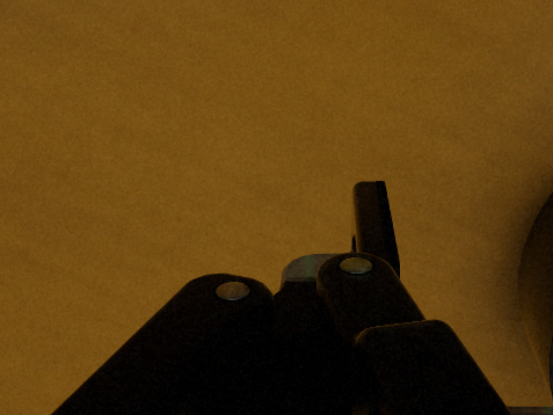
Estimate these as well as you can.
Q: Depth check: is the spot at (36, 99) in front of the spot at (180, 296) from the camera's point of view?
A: No.
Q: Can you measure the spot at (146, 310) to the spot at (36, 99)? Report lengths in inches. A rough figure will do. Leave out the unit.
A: 3
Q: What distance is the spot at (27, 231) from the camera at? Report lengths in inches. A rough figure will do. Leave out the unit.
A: 11
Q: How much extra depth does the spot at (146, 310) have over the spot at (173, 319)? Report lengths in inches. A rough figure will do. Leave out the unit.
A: 7
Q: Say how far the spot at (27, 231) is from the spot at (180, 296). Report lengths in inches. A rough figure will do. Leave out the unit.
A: 7
